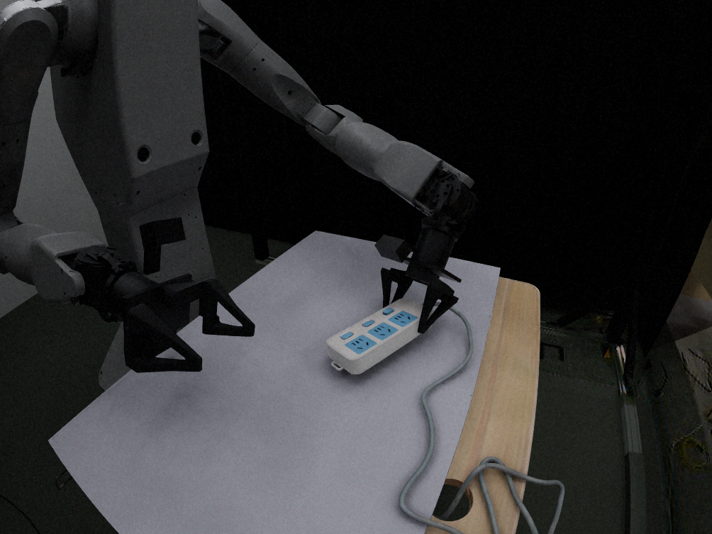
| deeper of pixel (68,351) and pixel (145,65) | Pixel (68,351). |
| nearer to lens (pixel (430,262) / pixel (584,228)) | Pixel (430,262). |
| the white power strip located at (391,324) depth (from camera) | 507 millimeters. |
